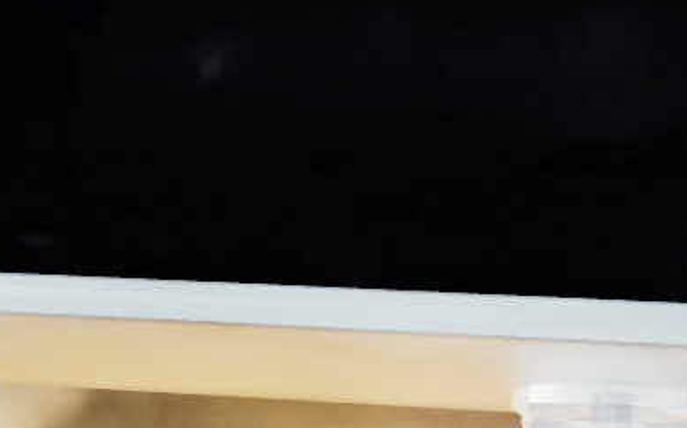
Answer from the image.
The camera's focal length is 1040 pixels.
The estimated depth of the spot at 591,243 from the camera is 8.0 cm.
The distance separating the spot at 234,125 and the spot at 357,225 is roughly 1.3 cm.
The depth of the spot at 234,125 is 8.5 cm.
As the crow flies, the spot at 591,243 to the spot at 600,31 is 1.6 cm.
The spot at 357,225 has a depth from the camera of 8.3 cm.
